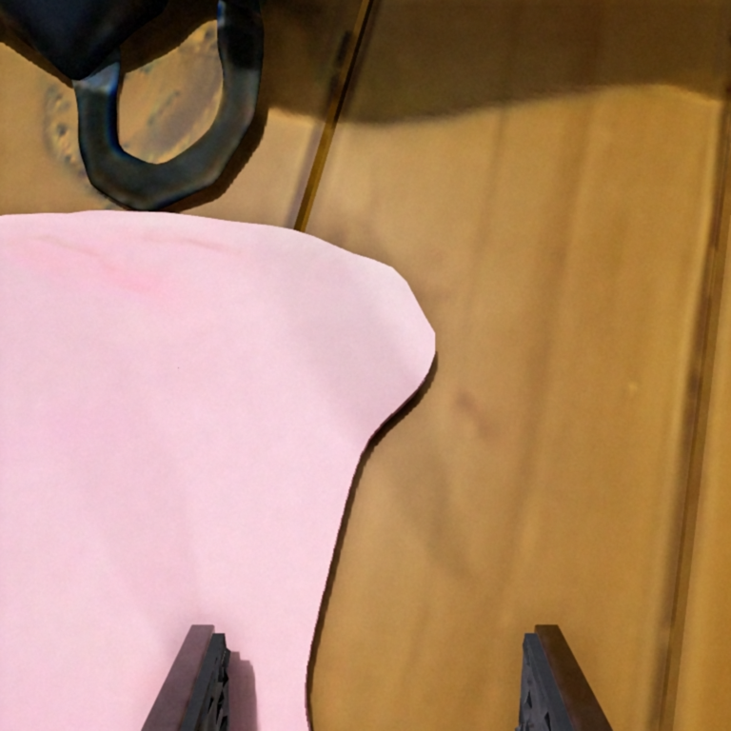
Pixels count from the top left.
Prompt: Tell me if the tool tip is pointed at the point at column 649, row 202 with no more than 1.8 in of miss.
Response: Nope.

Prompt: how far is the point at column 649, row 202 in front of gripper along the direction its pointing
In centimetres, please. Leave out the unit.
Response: 7.1

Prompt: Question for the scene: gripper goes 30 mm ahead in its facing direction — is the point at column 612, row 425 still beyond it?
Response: Yep.

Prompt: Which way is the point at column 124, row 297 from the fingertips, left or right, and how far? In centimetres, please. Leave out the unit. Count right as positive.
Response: -5.3

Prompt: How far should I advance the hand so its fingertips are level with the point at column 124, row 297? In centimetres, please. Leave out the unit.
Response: 4.5

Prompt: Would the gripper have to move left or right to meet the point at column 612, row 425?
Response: right

